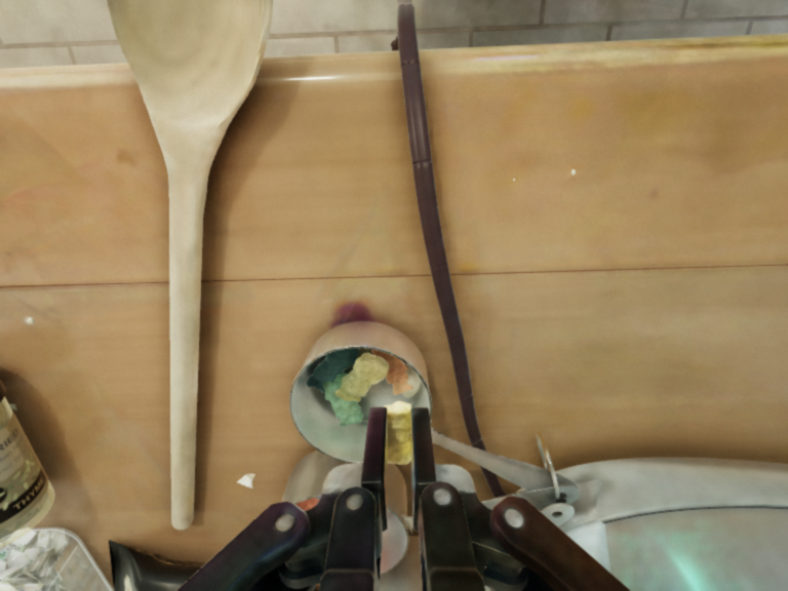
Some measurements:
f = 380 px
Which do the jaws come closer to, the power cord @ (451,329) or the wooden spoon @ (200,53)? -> the power cord
